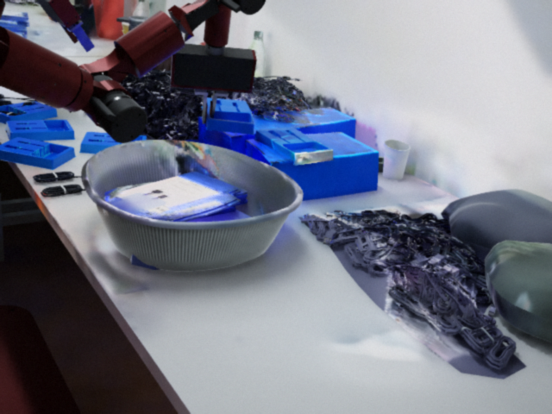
Say which is more distant from the camera: the grey basket @ <187, 254> or the blue tray @ <294, 136>. Reply in plain English.
Answer: Probably the blue tray.
Quick one: depth of pixel <109, 87>? Give it in cm. Reply in plain English.
Answer: 100.2 cm.
distance from the grey basket @ <187, 254> to the blue tray @ <294, 136>? Give it in cm. Reply in plain English.
Answer: Roughly 48.9 cm.
What is the depth value of pixel <382, 300>? Give it in cm. Reply in plain English.
Answer: Roughly 100.7 cm.
Distance of pixel <205, 241> from camera < 66 cm?
Answer: No.
Pixel <491, 223> is how far from the camera? Give it in cm. Reply in plain English.
Answer: 115.1 cm, roughly.
Looking at this photo, is pixel <24, 413> or pixel <231, 249> farther from where the picture was taken? Reply in plain English.
Answer: Pixel <24, 413>, by depth.
